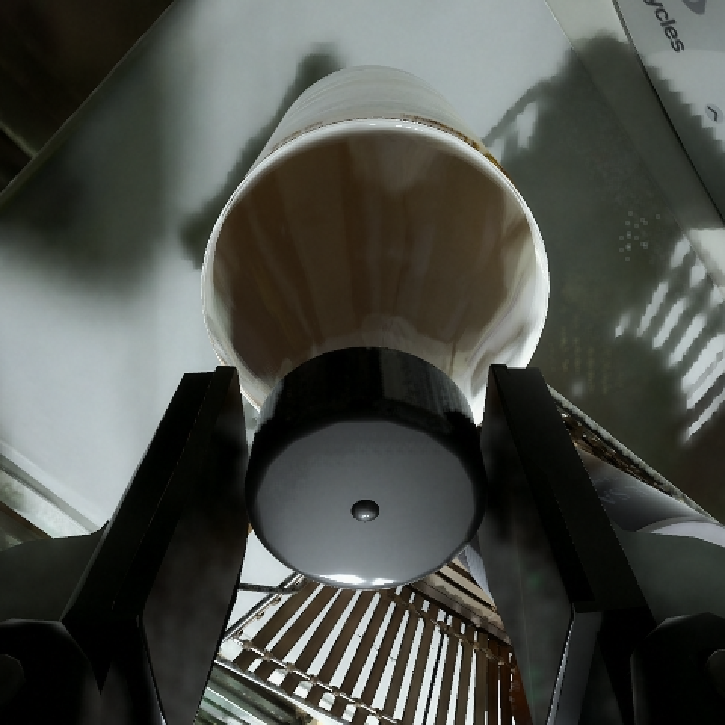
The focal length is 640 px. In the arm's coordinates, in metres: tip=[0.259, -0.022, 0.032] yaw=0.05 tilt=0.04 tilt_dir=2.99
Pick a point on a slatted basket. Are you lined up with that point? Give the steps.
Slatted basket: at (478, 615)
Going straight down, the gripper lands at: (373, 270)
Gap right in the image ≈ 0.076 m
Gap up in the image ≈ -0.351 m
Image right, in the arm's axes = (cos(yaw), sin(yaw)) = (cos(0.05), sin(0.05)) = (0.999, 0.050)
Image up, in the arm's axes = (-sin(yaw), cos(yaw)) = (-0.050, 0.999)
Move = gap right * image right + gap up * image up = 0.076 * (0.999, 0.050) + (-0.351) * (-0.050, 0.999) = (0.093, -0.347) m
Goal = tip + move = (0.259, -0.022) + (0.093, -0.347) = (0.352, -0.369) m
Distance to move = sqrt(0.093^2 + (-0.347)^2) = 0.359 m
Lined up (within 0.02 m)? 0.359 >= 0.02, so no
